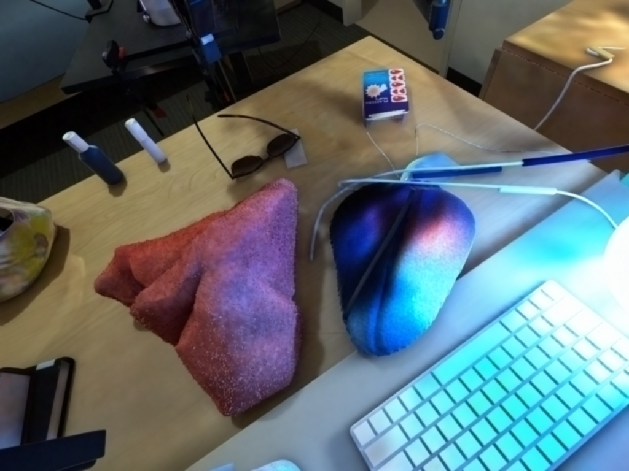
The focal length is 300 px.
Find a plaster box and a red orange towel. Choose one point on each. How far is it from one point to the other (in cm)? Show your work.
Plaster box: at (376, 106), depth ≈ 50.9 cm
Red orange towel: at (223, 257), depth ≈ 27.7 cm
Difference in the image plane ≈ 30.3 cm
Depth difference = 50.9 − 27.7 = 23.2 cm
Total distance = √(difference in the image plane² + depth difference²) = √(30.3² + 23.2²) = 38.2 cm
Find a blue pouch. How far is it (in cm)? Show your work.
Position in the image: (383, 311)
Edges: (336, 275), (467, 256)
Apparent size = √((467 − 336)² + (275 − 256)²) = 132 px
Physical size ≈ 15.1 cm
Depth = focal length × physical size / apparent size = 300 × 15.1 / 132 = 34.3 cm
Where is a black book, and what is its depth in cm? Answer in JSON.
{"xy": [52, 380], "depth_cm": 36.6}
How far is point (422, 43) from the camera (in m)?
1.93
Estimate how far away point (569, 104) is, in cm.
64.3
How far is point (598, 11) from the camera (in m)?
0.68
